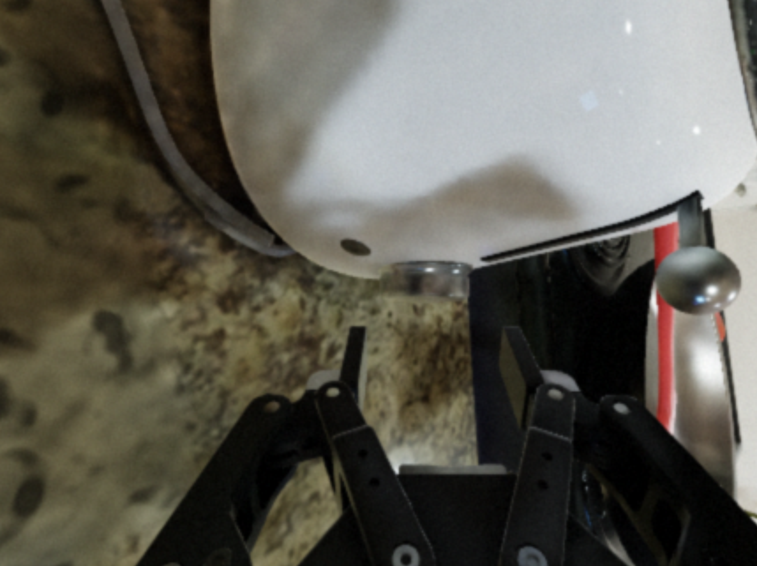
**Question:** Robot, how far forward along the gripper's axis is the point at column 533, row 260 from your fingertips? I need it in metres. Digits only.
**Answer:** 0.110

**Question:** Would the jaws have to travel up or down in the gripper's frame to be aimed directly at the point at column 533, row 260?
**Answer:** down

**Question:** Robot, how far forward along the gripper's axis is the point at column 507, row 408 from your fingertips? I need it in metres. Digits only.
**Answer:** 0.081

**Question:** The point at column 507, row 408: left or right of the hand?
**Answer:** right

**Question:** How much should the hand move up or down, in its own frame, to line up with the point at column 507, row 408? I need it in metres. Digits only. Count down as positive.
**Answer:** +0.120

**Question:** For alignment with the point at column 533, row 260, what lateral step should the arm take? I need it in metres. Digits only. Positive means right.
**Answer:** +0.082

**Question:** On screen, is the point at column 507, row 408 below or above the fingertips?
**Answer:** below

